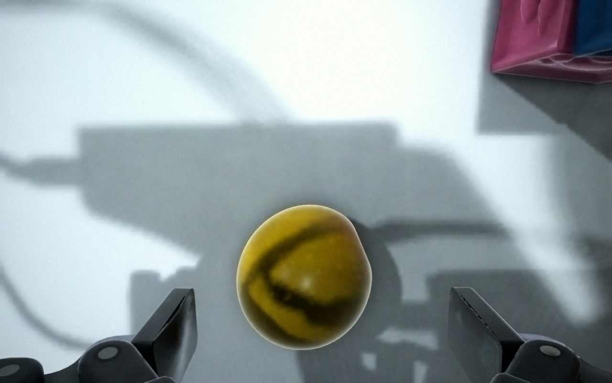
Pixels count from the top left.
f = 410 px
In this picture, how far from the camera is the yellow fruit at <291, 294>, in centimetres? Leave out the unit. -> 15
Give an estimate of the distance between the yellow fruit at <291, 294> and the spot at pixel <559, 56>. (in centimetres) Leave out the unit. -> 14
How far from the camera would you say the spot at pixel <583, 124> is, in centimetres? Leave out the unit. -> 20
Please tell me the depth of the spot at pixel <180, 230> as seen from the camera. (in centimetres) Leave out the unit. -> 20
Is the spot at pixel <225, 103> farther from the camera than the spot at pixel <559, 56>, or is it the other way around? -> spot at pixel <225, 103>
